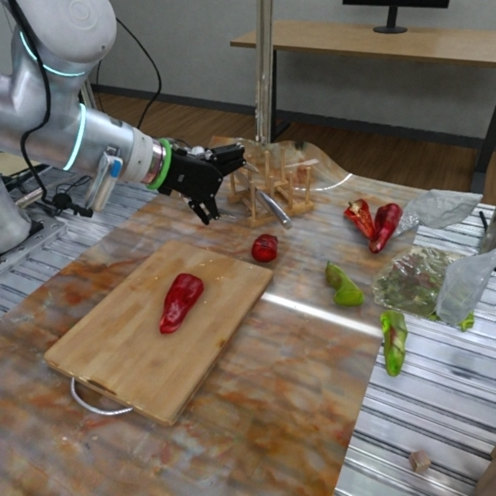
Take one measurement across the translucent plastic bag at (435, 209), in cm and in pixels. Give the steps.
Physical size ≈ 8.5 cm
Edges: (432, 189), (439, 229)
Apparent size = √((439 − 432)² + (229 − 189)²) = 41 px
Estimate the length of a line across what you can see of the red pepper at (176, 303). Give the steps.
Physical size ≈ 4.9 cm
Edges: (165, 296), (189, 311)
Apparent size = √((189 − 165)² + (311 − 296)²) = 28 px
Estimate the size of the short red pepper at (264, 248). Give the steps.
Physical size ≈ 5.9 cm
Edges: (264, 233), (264, 262)
Apparent size = 262 − 233 = 29 px
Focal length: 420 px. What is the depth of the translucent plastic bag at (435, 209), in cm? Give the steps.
Distance from the camera = focal length × physical size / apparent size = 420 × 8.5 / 41 = 87.1 cm
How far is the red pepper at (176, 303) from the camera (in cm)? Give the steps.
Distance from the camera = focal length × physical size / apparent size = 420 × 4.9 / 28 = 73.5 cm
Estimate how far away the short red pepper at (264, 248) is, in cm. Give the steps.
Distance from the camera = focal length × physical size / apparent size = 420 × 5.9 / 29 = 85.4 cm
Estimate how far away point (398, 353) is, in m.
0.613
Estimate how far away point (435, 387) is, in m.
0.595
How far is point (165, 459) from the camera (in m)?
0.526
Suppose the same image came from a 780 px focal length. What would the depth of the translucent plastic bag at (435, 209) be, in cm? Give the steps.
Distance from the camera = focal length × physical size / apparent size = 780 × 8.5 / 41 = 161.7 cm
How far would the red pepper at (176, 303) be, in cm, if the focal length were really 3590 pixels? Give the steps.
Distance from the camera = focal length × physical size / apparent size = 3590 × 4.9 / 28 = 628.2 cm
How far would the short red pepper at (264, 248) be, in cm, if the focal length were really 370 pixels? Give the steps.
Distance from the camera = focal length × physical size / apparent size = 370 × 5.9 / 29 = 75.3 cm
